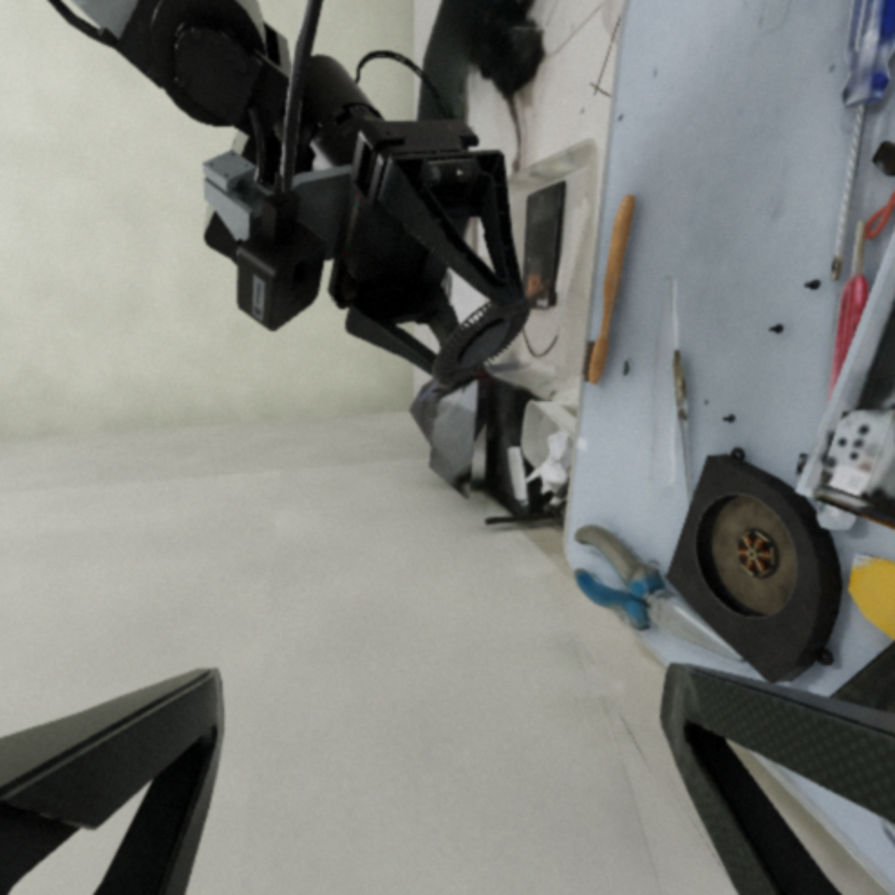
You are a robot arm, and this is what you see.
<question>how far is the blue screwdriver at [859, 91] off the gripper line vertically in the hand cam
A rough figure will do. Use a full sentence.</question>
<answer>From the hand camera's perspective, the blue screwdriver at [859, 91] is offset from the gripper centerline by 0.16 m up.</answer>
<question>How far away from the viewer does the wooden-handled brush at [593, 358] sit? A rough figure will do. Use a full sentence.</question>
<answer>The camera depth at the wooden-handled brush is 0.37 m.</answer>
<question>Looking at this photo, what's the depth of the black laptop fan at [747, 595]? A rough figure will do. Use a full sentence.</question>
<answer>The black laptop fan at [747, 595] sits 0.27 m from the camera.</answer>
<question>Sideways move to line up with the wooden-handled brush, please. A rough figure will do. Use a full sentence.</question>
<answer>To line the gripper up with the wooden-handled brush, it needs to move 0.14 m to the right.</answer>
<question>In the end effector's frame, what displacement reaches the black round fan impeller? A rough figure will do. Use a full sentence.</question>
<answer>Along the gripper's own axes, the black round fan impeller is offset from the fingertips by 0.04 m to the right, 0.08 m up and 0.19 m forward.</answer>
<question>In the approach direction, what's the distance between the fingertips and the blue screwdriver at [859, 91]? A rough figure will do. Use a full sentence.</question>
<answer>Depth-wise, along the approach, the blue screwdriver at [859, 91] lies in front of the fingers by 0.12 m.</answer>
<question>Tell me the horizontal and vertical moves to align the end effector with pixel [454, 152]. A rough figure will do. Use a full sentence.</question>
<answer>In the plane normal to the approach direction, the tool must move to align with pixel [454, 152] by 0.02 m to the right and 0.17 m up.</answer>
